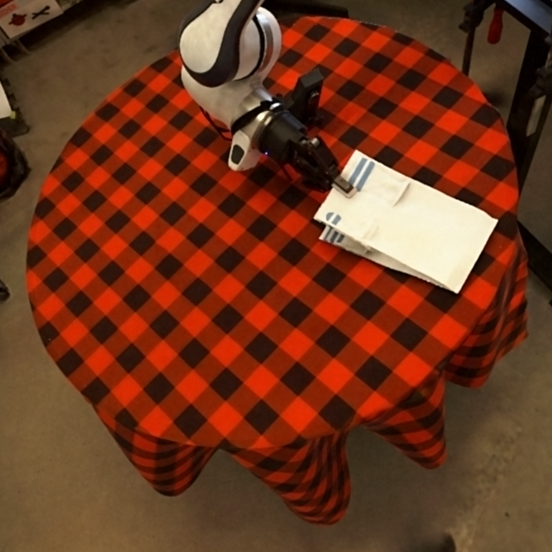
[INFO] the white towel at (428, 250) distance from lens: 85.4 centimetres.
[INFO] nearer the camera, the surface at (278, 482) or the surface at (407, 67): The surface at (278, 482).
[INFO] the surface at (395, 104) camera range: 104.1 centimetres.
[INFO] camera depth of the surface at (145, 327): 93.3 centimetres.
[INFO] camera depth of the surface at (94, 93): 239.6 centimetres.
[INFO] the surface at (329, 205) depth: 87.5 centimetres.
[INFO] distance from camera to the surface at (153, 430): 84.2 centimetres.
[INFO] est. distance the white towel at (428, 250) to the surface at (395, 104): 33.4 centimetres.
